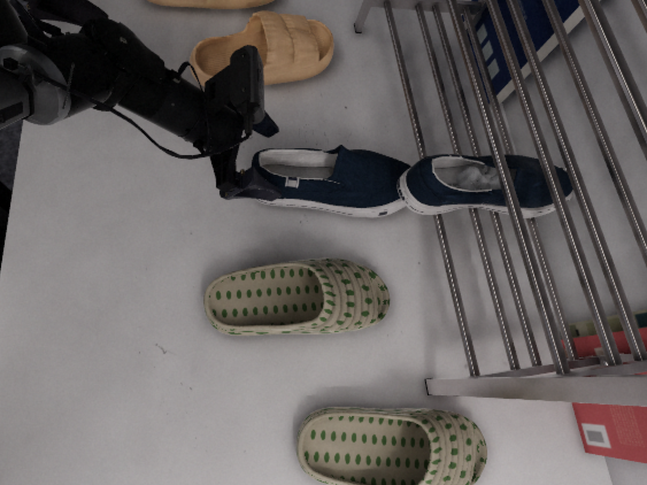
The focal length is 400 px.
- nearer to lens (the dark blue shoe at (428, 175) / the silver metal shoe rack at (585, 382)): The silver metal shoe rack.
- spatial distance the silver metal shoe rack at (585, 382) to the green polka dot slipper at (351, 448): 285 millimeters.
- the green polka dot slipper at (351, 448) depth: 486 millimeters.
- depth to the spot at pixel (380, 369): 548 millimeters.
